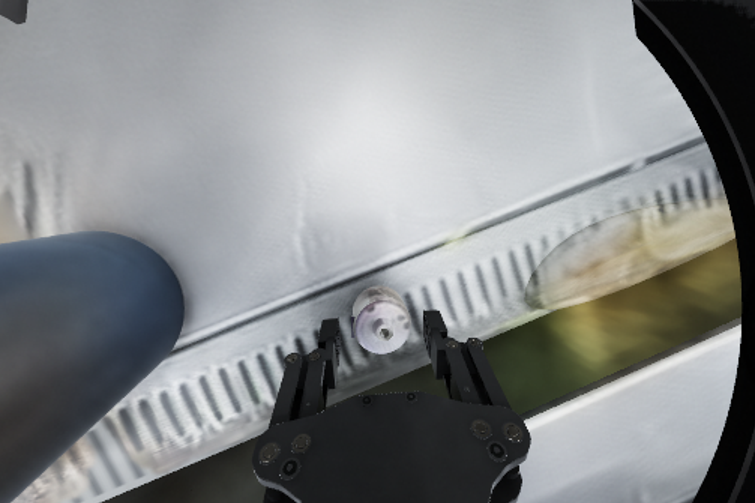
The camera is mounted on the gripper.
> How far must the jaws travel forward to reach the level of point x=469, y=41 in m? Tell me briefly.
Point x=469, y=41 is 0.068 m ahead.
> How far must the jaws travel forward to reach the level of point x=434, y=3 in m? Tell me briefly.
Point x=434, y=3 is 0.073 m ahead.
> How far must the jaws travel forward to reach the level of point x=345, y=374 in m? Tell me briefly.
Point x=345, y=374 is 0.010 m ahead.
> Is point x=469, y=41 further left than the gripper is?
no
> lateral/vertical alignment correction for point x=434, y=3
I need it in m. Tell me briefly.
Needs 0.035 m to the right and 0.167 m up to point at point x=434, y=3.
